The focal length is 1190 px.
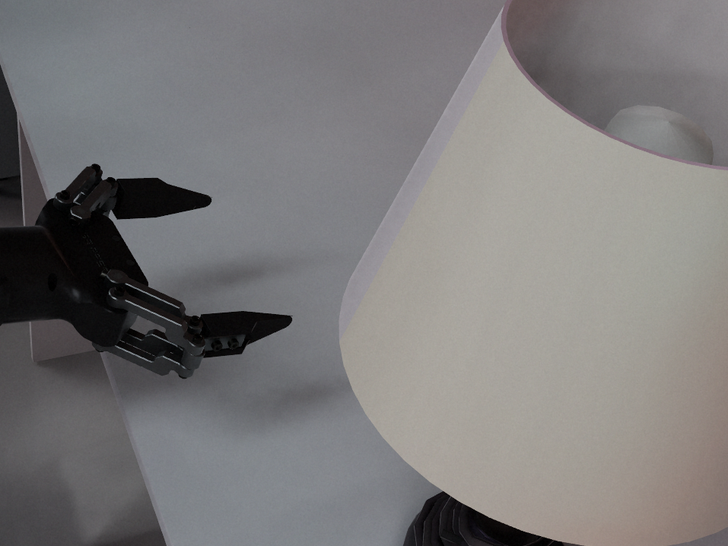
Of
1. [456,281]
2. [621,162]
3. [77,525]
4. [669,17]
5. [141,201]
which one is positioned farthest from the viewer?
[77,525]

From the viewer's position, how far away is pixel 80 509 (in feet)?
5.14

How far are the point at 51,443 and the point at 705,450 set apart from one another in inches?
50.95

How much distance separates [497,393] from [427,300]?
4.8 centimetres

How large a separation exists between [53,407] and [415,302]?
127.7 centimetres

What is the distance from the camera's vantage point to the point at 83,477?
160.2 cm

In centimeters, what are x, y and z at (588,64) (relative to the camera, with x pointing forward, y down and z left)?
(56.7, -9.9, -10.7)

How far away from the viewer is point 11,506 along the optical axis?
5.099ft

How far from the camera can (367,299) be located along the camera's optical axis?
1.763ft

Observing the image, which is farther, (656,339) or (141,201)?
(141,201)

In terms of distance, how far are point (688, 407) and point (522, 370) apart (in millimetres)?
66

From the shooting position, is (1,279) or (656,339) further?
(1,279)

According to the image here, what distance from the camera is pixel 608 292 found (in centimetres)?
44.0

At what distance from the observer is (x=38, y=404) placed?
167.6cm

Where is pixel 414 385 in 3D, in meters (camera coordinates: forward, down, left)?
(0.503, 0.048, -0.021)

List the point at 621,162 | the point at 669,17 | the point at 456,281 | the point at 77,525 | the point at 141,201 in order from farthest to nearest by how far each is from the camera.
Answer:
the point at 77,525
the point at 141,201
the point at 669,17
the point at 456,281
the point at 621,162

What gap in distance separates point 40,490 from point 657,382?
1.27 metres

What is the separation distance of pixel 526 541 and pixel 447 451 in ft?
0.65

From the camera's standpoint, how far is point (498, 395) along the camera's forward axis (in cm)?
47.6

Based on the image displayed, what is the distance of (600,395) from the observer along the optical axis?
0.46 meters

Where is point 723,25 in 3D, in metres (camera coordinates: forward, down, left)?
(0.529, -0.110, -0.160)

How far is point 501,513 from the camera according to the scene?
497 mm

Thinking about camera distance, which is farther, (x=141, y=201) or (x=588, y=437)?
(x=141, y=201)
